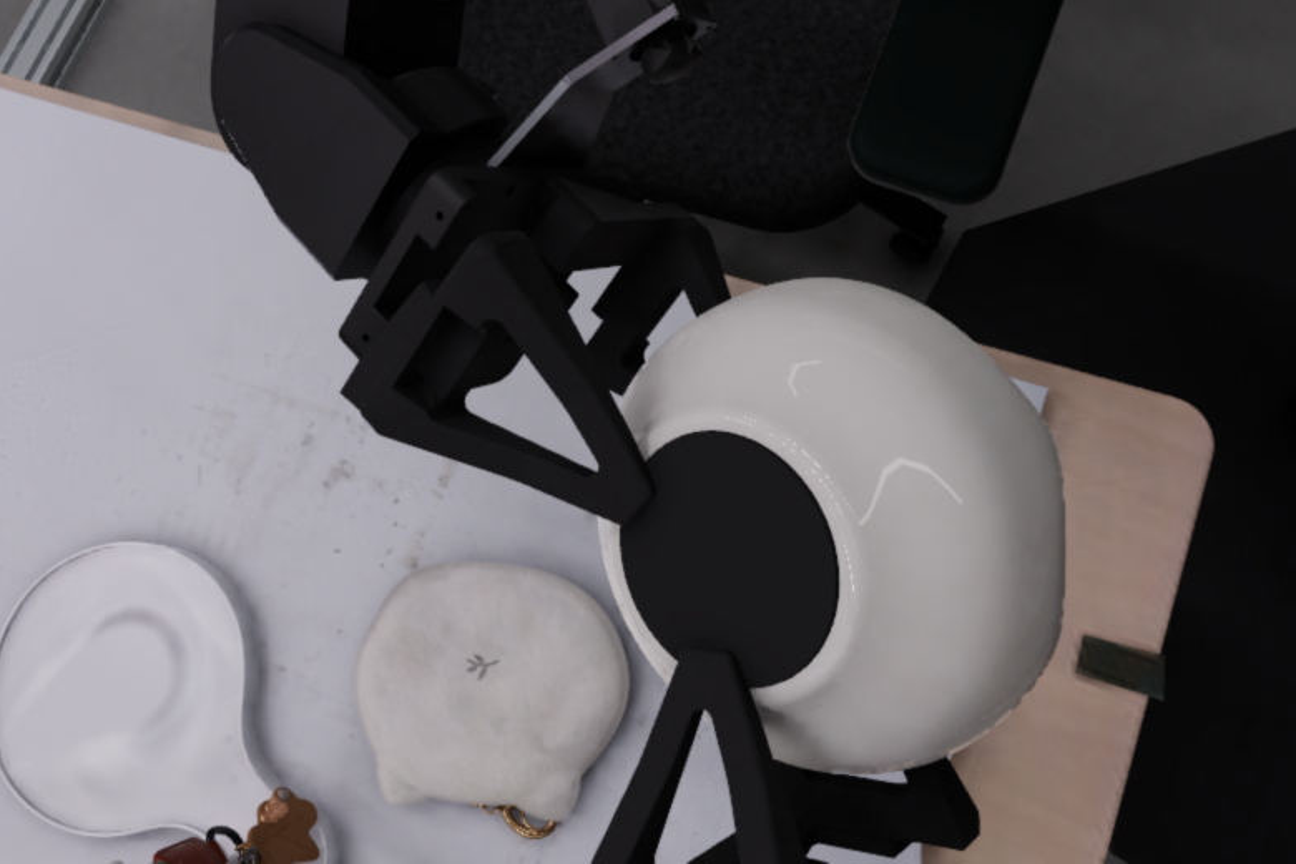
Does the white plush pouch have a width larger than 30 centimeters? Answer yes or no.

No

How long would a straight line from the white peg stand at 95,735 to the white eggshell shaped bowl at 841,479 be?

Approximately 56.6 centimeters

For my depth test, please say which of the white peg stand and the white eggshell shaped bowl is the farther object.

The white peg stand

